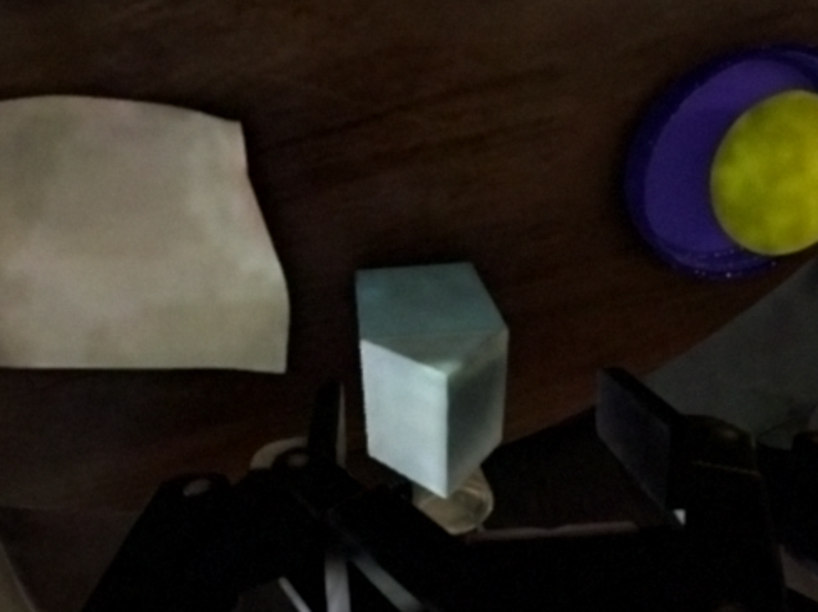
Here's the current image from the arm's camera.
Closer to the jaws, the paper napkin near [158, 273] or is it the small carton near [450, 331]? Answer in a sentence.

The small carton sits closer.

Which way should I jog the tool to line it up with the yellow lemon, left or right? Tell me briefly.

From what I can see, right.

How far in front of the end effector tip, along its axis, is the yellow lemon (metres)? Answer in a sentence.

That'd be 0.017 m.

